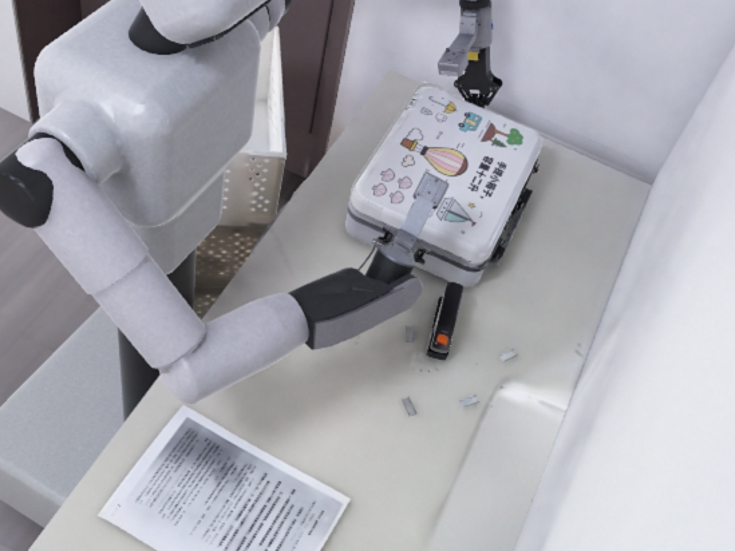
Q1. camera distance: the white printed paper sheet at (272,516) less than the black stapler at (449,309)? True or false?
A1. True.

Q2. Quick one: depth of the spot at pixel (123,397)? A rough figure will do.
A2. 6 ft.

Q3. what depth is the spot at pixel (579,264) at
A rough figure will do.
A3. 6 ft.

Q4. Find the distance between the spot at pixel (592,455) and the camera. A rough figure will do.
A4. 4 ft.

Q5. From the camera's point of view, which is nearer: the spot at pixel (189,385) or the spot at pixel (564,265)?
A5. The spot at pixel (189,385).

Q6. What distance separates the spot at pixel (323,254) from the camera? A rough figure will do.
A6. 5 ft.

